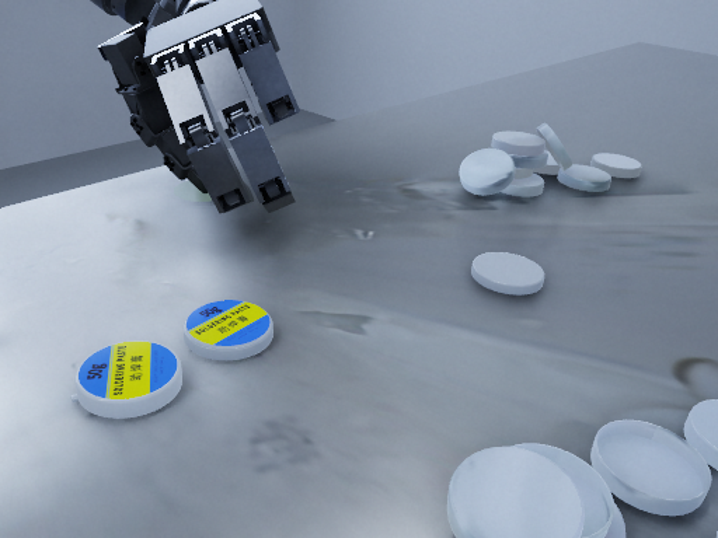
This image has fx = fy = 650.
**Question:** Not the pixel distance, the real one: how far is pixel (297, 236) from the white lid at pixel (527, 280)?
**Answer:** ~7.0 inches.

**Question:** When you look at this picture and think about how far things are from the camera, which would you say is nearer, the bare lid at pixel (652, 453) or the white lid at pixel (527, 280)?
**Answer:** The bare lid.

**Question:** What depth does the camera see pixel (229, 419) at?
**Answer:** ~12.6 inches.

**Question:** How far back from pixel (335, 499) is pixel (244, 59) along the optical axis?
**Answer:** ~7.0 inches.

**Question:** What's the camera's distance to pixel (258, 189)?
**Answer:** ~18.4 inches.

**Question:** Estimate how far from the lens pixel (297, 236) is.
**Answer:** ~19.9 inches.

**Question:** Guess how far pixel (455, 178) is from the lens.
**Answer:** ~25.4 inches.

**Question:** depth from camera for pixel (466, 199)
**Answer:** ~23.6 inches.

